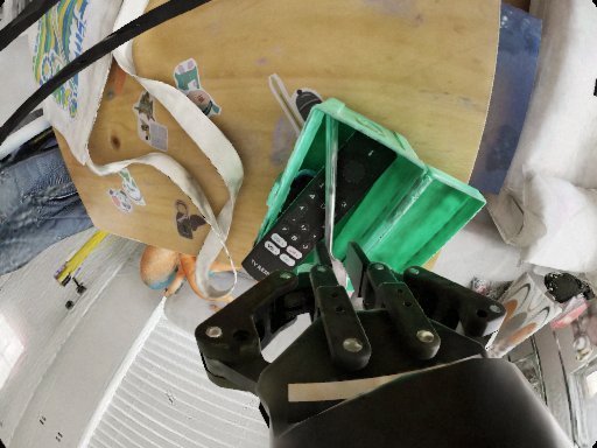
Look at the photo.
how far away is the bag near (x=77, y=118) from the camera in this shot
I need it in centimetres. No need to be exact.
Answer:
24 centimetres
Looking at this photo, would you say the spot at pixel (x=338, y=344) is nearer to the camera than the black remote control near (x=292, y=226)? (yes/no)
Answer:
Yes
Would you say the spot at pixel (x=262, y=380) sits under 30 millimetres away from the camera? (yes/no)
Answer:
No
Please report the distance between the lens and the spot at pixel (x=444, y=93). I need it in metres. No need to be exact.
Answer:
0.15 metres
